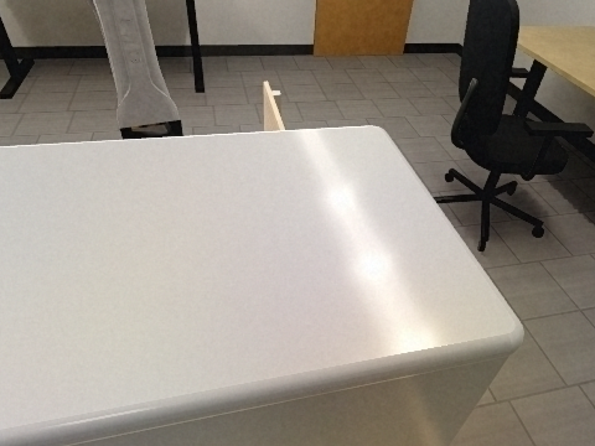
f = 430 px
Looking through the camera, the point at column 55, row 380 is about 4.7in away.
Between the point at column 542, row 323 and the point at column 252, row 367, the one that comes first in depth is the point at column 252, row 367.
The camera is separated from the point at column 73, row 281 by 5.7in.
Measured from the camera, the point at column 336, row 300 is 5.6in away.
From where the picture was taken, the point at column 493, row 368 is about 5.8in away.
